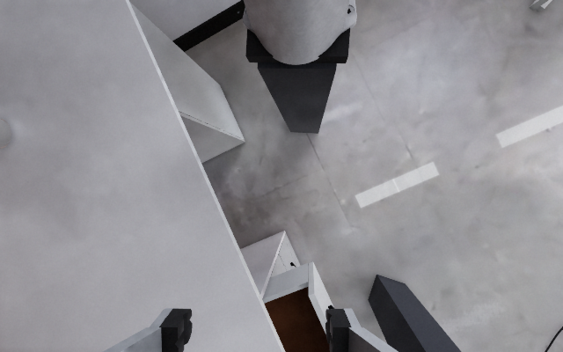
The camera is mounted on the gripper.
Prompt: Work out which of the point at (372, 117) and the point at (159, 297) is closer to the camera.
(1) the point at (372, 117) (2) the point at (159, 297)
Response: (2) the point at (159, 297)

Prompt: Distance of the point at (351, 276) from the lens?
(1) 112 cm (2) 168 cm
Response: (1) 112 cm

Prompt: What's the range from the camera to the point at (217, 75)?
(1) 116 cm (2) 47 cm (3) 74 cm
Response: (1) 116 cm

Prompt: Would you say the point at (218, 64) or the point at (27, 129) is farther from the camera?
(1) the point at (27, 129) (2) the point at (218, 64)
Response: (2) the point at (218, 64)

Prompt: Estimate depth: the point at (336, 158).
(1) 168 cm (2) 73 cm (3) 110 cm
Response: (3) 110 cm

